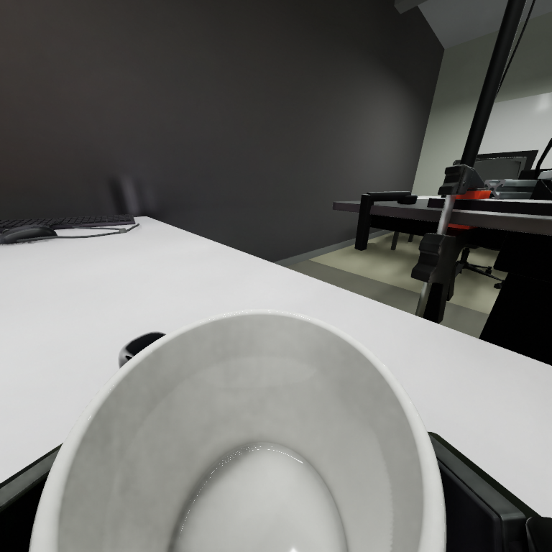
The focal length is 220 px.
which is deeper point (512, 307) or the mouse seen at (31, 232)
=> The mouse seen at (31, 232).
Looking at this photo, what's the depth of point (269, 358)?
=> About 10.1 centimeters.
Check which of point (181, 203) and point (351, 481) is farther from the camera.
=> Point (181, 203).
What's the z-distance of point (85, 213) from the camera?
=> About 124.5 centimeters.
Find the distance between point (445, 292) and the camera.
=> About 31.3 centimeters.
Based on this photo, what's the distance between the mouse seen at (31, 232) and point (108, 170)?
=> About 88.6 centimeters.
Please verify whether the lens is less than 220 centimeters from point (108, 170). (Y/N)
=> Y.
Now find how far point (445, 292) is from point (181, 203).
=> About 167.0 centimeters.
